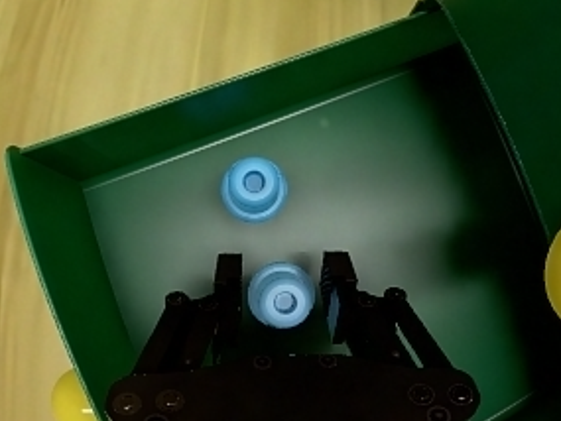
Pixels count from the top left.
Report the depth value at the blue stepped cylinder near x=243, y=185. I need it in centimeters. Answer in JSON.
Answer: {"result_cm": 15.9}
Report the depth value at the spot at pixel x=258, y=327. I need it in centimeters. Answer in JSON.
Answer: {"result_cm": 19.4}
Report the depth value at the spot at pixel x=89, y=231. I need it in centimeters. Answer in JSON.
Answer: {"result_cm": 18.6}
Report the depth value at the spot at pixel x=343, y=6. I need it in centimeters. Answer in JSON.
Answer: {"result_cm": 29.4}
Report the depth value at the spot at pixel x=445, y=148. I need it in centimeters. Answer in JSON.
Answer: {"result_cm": 20.4}
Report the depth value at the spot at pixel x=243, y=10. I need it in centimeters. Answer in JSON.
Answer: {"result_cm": 29.0}
